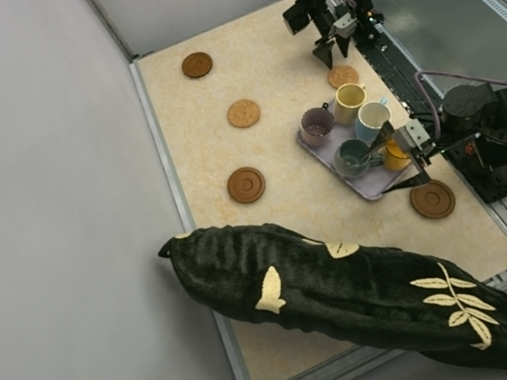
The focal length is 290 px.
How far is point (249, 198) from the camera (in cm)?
82.0
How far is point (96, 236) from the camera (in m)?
0.387
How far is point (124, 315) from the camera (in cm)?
37.2
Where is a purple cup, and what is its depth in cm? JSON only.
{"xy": [322, 121], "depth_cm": 86.0}
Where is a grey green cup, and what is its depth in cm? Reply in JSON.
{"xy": [353, 166], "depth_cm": 74.4}
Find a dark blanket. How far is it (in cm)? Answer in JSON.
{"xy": [210, 273], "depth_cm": 43.4}
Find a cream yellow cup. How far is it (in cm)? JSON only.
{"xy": [347, 94], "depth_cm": 86.1}
